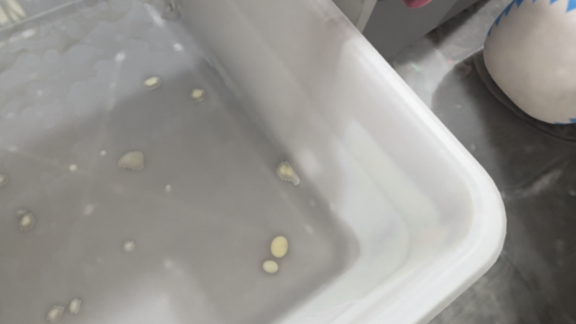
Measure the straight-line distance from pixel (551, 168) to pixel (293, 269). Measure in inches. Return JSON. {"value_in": 10.5}
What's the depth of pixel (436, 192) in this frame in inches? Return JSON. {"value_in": 9.7}
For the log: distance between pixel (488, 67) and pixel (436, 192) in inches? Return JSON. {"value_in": 9.4}
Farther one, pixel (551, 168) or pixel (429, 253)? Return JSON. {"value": "pixel (551, 168)"}
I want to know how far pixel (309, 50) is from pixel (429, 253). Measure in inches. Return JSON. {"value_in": 5.5}
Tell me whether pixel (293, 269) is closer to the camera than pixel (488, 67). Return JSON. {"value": true}
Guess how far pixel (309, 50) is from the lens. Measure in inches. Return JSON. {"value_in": 11.1}
